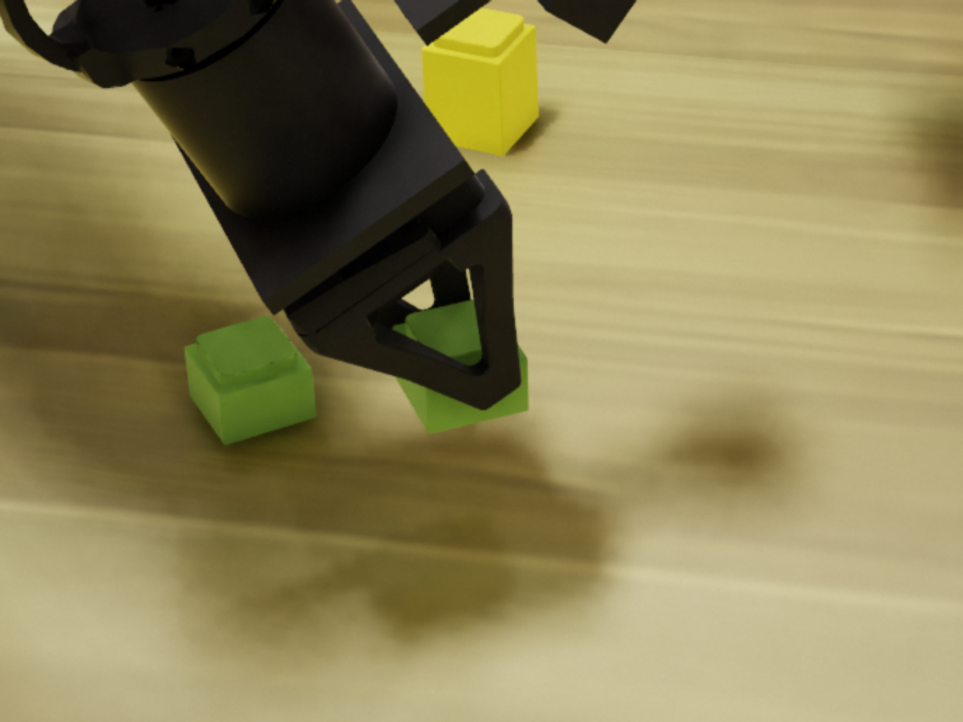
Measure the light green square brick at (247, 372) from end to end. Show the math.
Physical size ≈ 3.7 cm
Endpoints: (233, 324), (266, 432)
Apparent size = √((266 − 233)² + (432 − 324)²) = 113 px
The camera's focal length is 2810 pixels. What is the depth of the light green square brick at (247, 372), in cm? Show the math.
Depth = focal length × physical size / apparent size = 2810 × 3.7 / 113 = 92.0 cm
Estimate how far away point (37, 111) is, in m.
1.069
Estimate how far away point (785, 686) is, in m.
0.786
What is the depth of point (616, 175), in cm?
101.6
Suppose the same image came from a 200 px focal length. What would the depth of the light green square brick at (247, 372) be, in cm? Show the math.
Depth = focal length × physical size / apparent size = 200 × 3.7 / 113 = 6.5 cm
